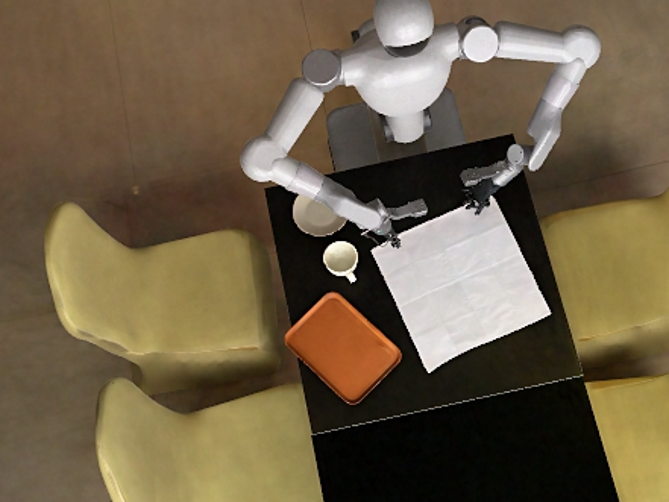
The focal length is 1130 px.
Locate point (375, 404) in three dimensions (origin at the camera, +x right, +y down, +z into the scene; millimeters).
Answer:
(119, 444, 3266)

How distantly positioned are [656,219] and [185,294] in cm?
155.6

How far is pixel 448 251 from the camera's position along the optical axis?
3.406 metres

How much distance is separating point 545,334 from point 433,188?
1.881 feet

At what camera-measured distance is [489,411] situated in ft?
10.589

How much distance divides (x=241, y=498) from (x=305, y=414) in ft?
1.068

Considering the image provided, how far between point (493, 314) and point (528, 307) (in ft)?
0.345

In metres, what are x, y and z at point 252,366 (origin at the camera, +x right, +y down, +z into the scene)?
(-0.282, 0.397, 3.888)

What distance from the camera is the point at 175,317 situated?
3.739m

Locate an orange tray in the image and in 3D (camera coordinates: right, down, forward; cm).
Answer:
[323,340], at (-3.1, 26.5, 334.8)

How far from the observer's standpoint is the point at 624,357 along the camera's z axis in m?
3.844

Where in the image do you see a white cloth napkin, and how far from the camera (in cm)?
(474,282), 336.8 cm

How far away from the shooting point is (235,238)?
3841 millimetres

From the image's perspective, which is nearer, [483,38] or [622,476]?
[483,38]

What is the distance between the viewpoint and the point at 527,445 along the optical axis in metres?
3.180

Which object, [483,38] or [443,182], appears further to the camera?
[443,182]

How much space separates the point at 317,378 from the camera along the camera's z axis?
3.311m

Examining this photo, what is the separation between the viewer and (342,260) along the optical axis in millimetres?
3431

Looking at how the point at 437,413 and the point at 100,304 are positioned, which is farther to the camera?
the point at 100,304

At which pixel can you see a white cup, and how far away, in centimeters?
(342, 261), 343.0 centimeters
